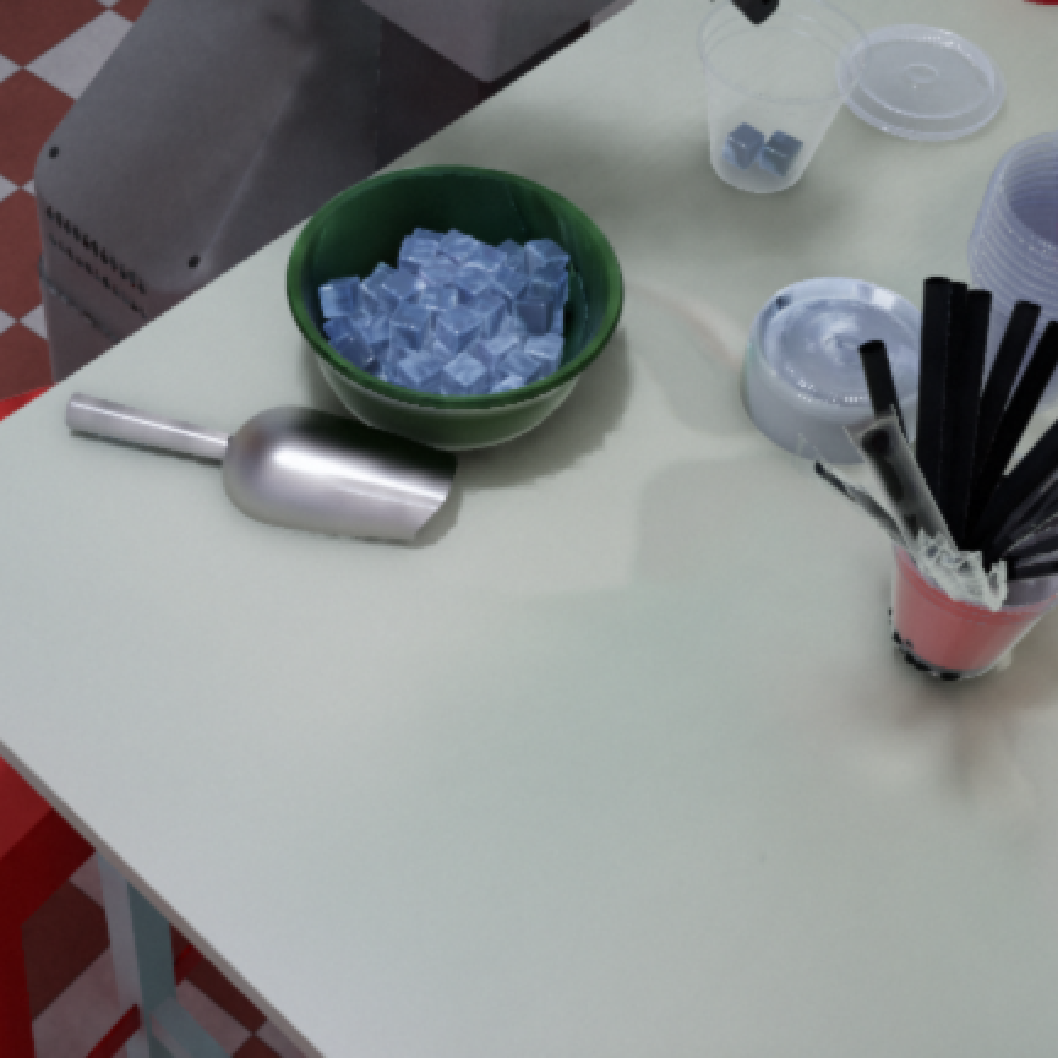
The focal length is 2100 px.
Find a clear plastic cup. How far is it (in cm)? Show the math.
Pixel: (755, 140)
Edge pixels: (707, 96), (847, 96)
Size in pixels = 847 − 707 = 140 px
True size ≈ 7.7 cm
Depth = focal length × true size / size in pixels = 2100 × 7.7 / 140 = 115.5 cm
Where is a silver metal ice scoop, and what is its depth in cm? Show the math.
Pixel: (326, 454)
Edge pixels: (66, 421), (445, 497)
Size in pixels = √((445 − 66)² + (497 − 421)²) = 387 px
True size ≈ 20.6 cm
Depth = focal length × true size / size in pixels = 2100 × 20.6 / 387 = 111.8 cm
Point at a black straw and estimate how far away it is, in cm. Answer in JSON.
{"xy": [929, 312], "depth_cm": 94.1}
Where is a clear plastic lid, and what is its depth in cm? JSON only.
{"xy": [914, 57], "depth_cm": 128.1}
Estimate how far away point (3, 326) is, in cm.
217.2
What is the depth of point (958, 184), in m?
1.228
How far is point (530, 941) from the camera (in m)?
0.931
